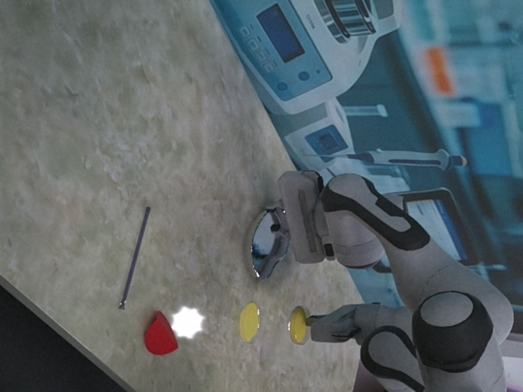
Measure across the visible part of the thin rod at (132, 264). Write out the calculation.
Physical size ≈ 17.4 cm
Edge pixels: (121, 309), (148, 206)
Size in the image = √((148 − 121)² + (309 − 206)²) = 106 px
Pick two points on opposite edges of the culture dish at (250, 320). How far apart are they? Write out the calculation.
Physical size ≈ 9.2 cm
Edge pixels: (250, 301), (250, 344)
Size in the image = 344 − 301 = 43 px
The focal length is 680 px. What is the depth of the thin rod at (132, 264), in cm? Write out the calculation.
Depth = focal length × physical size ÷ size in the image = 680 × 17.4 ÷ 106 = 111.6 cm
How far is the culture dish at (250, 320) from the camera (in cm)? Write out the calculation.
Depth = focal length × physical size ÷ size in the image = 680 × 9.2 ÷ 43 = 145.5 cm
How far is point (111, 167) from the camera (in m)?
1.04
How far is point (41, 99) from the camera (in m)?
0.91
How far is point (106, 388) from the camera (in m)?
2.11
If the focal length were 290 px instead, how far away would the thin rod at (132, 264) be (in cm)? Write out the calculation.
Depth = focal length × physical size ÷ size in the image = 290 × 17.4 ÷ 106 = 47.6 cm
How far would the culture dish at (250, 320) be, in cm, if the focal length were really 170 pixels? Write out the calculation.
Depth = focal length × physical size ÷ size in the image = 170 × 9.2 ÷ 43 = 36.4 cm
